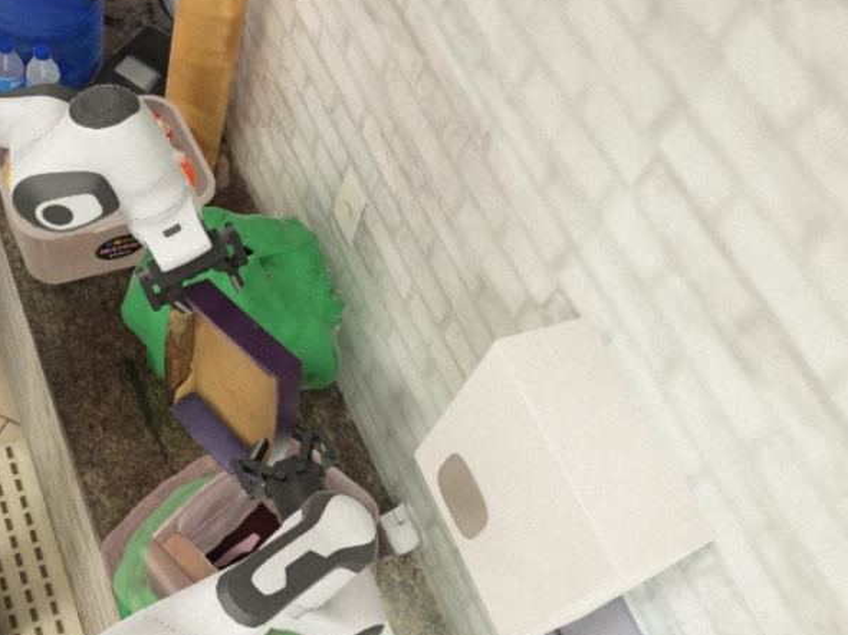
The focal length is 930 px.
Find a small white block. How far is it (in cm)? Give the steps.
Position in the image: (397, 523)
Edges: (384, 510), (402, 555)
Apparent size = √((402 − 384)² + (555 − 510)²) = 48 px
Real size ≈ 9.0 cm
Distance from the camera = focal length × real size ÷ apparent size = 930 × 9.0 ÷ 48 = 174.4 cm
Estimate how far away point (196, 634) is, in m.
0.82
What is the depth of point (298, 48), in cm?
161.0
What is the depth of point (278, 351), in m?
1.18
